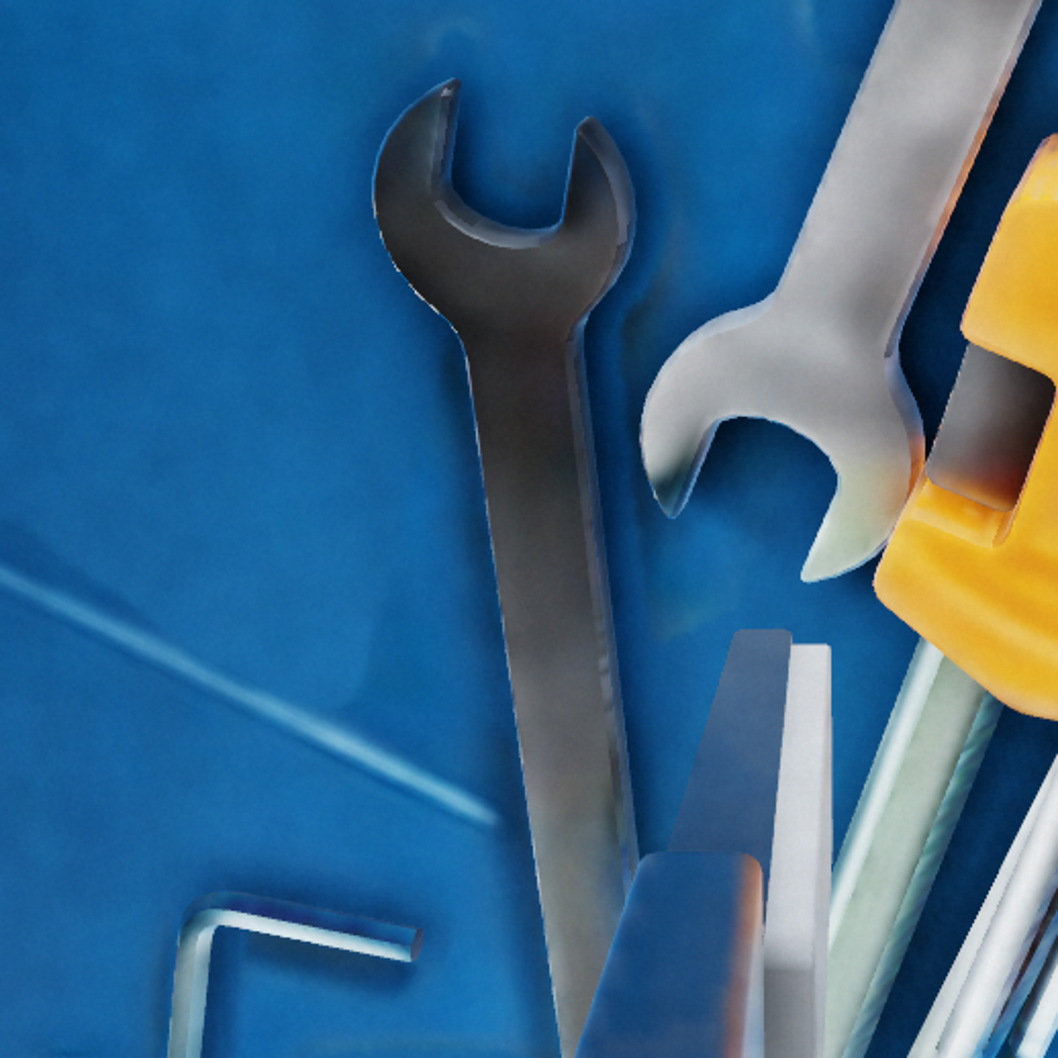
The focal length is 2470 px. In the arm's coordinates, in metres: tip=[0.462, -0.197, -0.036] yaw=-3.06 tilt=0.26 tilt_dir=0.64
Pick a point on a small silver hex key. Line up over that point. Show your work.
Small silver hex key: pixel (237, 914)
Spot straight below the gripper: (1049, 539)
Offset right in the picture ~ -0.094 m
Offset up in the picture ~ -0.066 m
Picture right, in the arm's axes = (cos(yaw), sin(yaw)) = (cos(-3.06), sin(-3.06)) = (-0.997, -0.082)
Picture up, in the arm's axes = (-sin(yaw), cos(yaw)) = (0.082, -0.997)
Move = offset right * picture right + offset up * picture up = -0.094 * (-0.997, -0.082) + (-0.066) * (0.082, -0.997) = (0.088, 0.074) m
New position = tip + move = (0.462, -0.197) + (0.088, 0.074) = (0.550, -0.123) m
Length of the move = sqrt(0.088**2 + 0.074**2) = 0.115 m
Already lined up (within 0.02 m)? 0.115 >= 0.02, so no
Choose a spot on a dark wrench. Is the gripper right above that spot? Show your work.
Dark wrench: pixel (534, 325)
Spot straight below the gripper: (1049, 539)
Offset right in the picture ~ -0.054 m
Offset up in the picture ~ 0.010 m
Picture right, in the arm's axes = (cos(yaw), sin(yaw)) = (cos(-3.06), sin(-3.06)) = (-0.997, -0.082)
Picture up, in the arm's axes = (-sin(yaw), cos(yaw)) = (0.082, -0.997)
Move = offset right * picture right + offset up * picture up = -0.054 * (-0.997, -0.082) + 0.010 * (0.082, -0.997) = (0.055, -0.006) m
New position = tip + move = (0.462, -0.197) + (0.055, -0.006) = (0.517, -0.203) m
Length of the move = sqrt(0.055**2 + (-0.006)**2) = 0.055 m
Lined up (within 0.02 m)? 0.055 >= 0.02, so no
